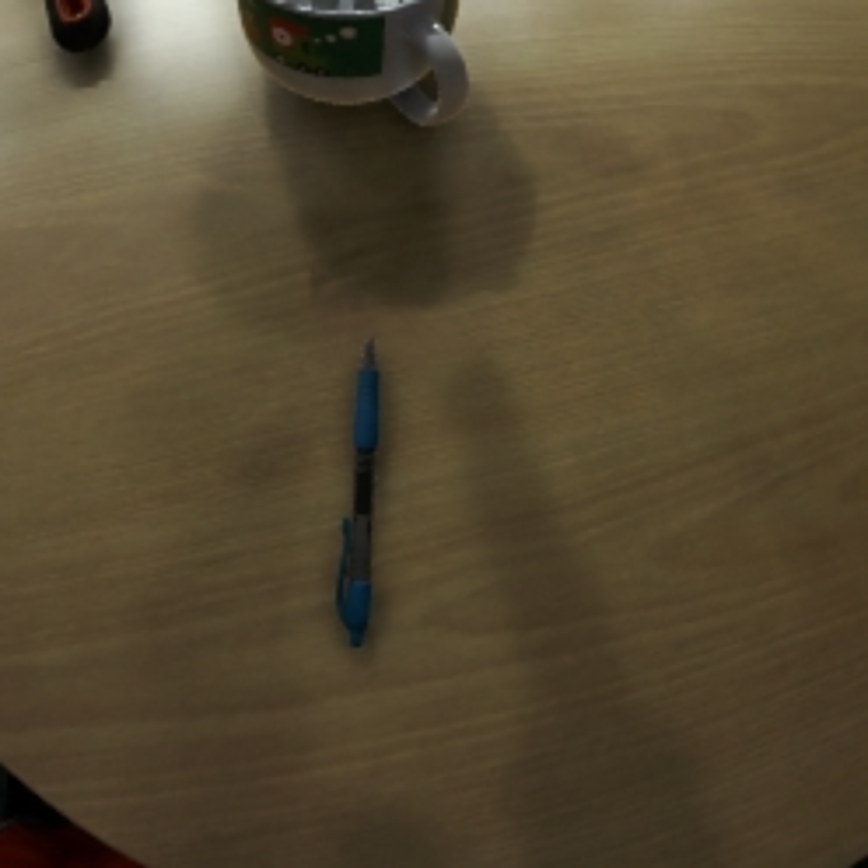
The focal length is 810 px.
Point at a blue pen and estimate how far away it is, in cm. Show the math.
Position in the image: (355, 530)
Opposite edges: (351, 647), (364, 339)
Apparent size = √((364 − 351)² + (647 − 339)²) = 308 px
Physical size ≈ 13.8 cm
Depth = focal length × physical size / apparent size = 810 × 13.8 / 308 = 36.3 cm
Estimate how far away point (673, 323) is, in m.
0.40
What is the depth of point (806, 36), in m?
0.48
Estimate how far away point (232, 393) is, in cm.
36.8
